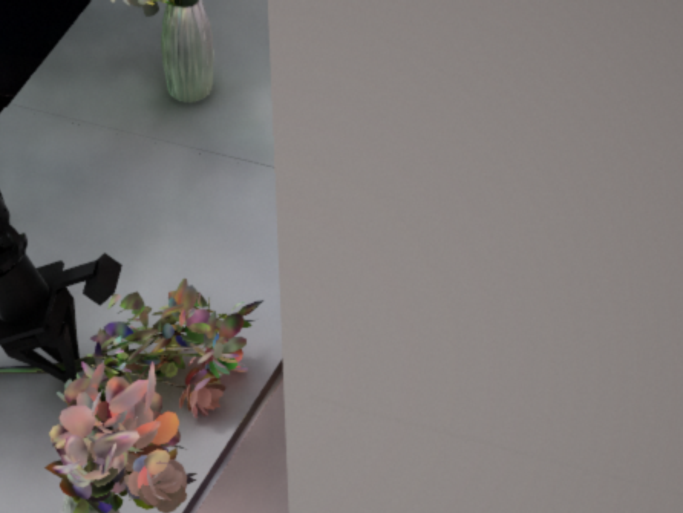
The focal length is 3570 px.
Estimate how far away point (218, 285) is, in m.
3.69
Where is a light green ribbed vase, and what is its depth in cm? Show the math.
Pixel: (183, 45)
Edge pixels: (161, 51), (214, 51)
Apparent size = 214 - 161 = 53 px
Physical size ~ 5.8 cm
Distance = focal length * physical size / apparent size = 3570 * 5.8 / 53 = 390.7 cm
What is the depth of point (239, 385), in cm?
357.2
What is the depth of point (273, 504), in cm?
324.1
